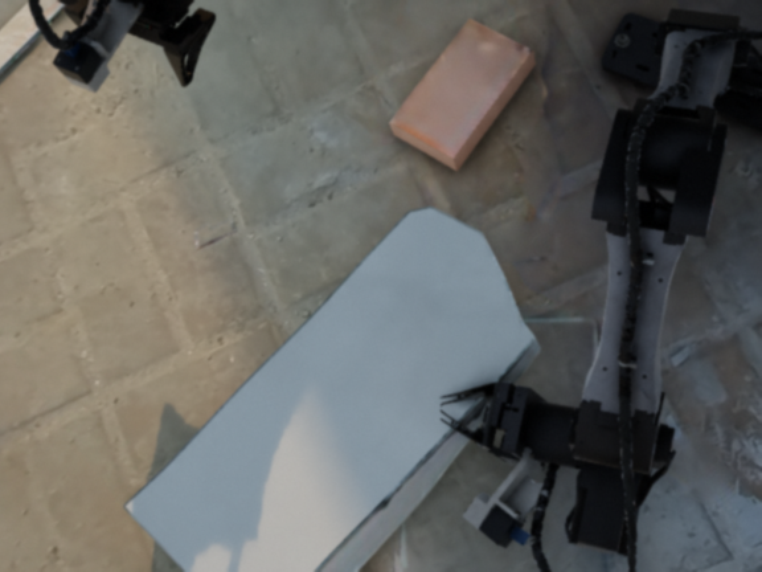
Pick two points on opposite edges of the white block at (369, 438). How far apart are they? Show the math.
True size ≈ 20.8 cm
Opposite edges: (277, 349), (427, 494)
Size in the image = √((427 − 277)² + (494 − 349)²) = 209 px
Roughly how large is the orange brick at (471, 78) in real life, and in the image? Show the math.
True size ≈ 15.2 cm
Opposite edges: (420, 150), (504, 35)
Size in the image = √((504 − 420)² + (150 − 35)²) = 142 px
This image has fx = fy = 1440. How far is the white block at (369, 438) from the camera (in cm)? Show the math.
Distance from the camera = focal length × true size / size in the image = 1440 × 20.8 / 209 = 143.3 cm
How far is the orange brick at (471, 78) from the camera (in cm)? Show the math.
Distance from the camera = focal length × true size / size in the image = 1440 × 15.2 / 142 = 154.1 cm
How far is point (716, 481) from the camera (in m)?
1.411
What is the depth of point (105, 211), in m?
1.665
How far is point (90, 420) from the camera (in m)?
1.592
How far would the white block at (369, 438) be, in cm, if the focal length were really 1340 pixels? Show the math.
Distance from the camera = focal length × true size / size in the image = 1340 × 20.8 / 209 = 133.4 cm
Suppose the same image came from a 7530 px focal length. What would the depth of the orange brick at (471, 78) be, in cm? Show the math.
Distance from the camera = focal length × true size / size in the image = 7530 × 15.2 / 142 = 806.0 cm
